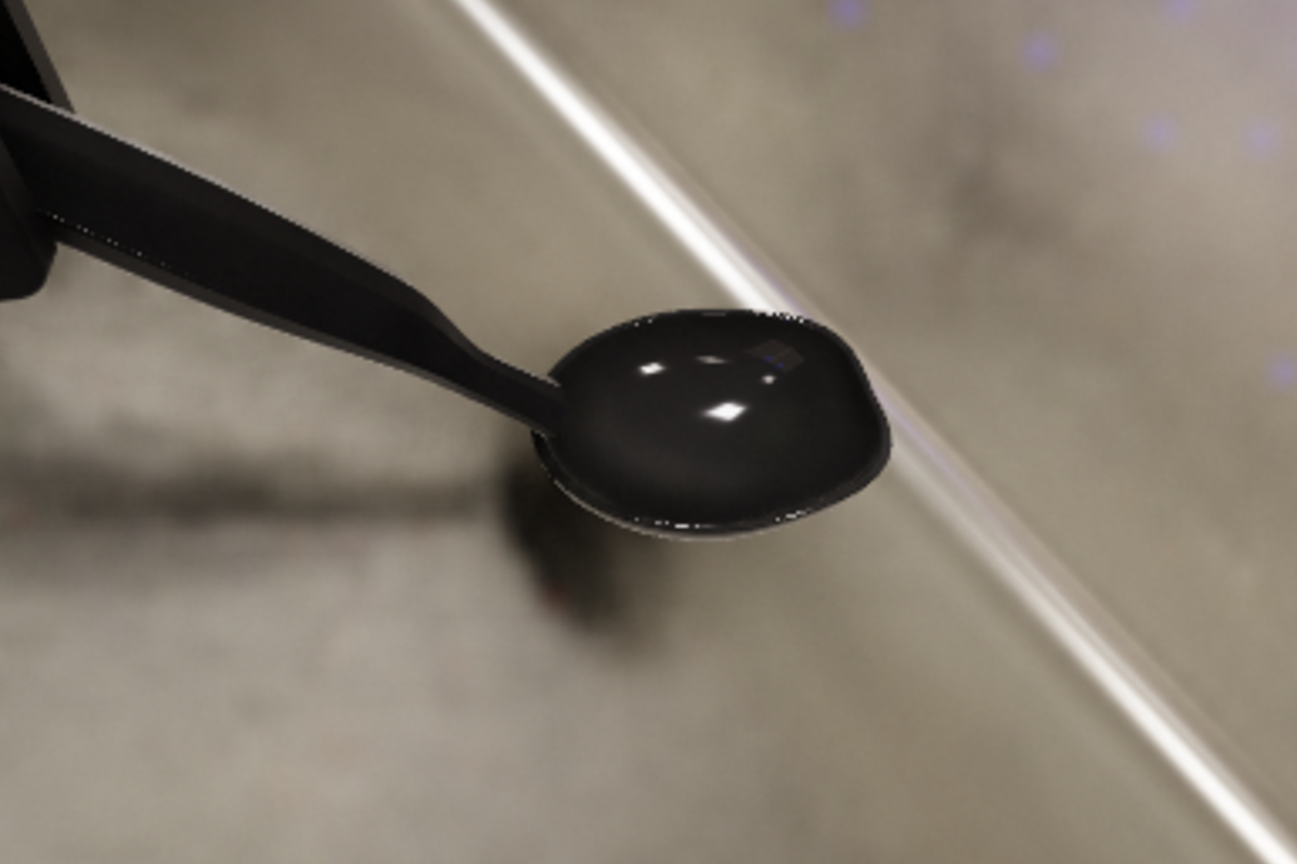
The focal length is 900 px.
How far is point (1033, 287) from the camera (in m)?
0.231
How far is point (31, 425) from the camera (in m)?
0.127
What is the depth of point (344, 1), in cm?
25.5
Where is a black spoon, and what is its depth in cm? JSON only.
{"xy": [747, 438], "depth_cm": 18.9}
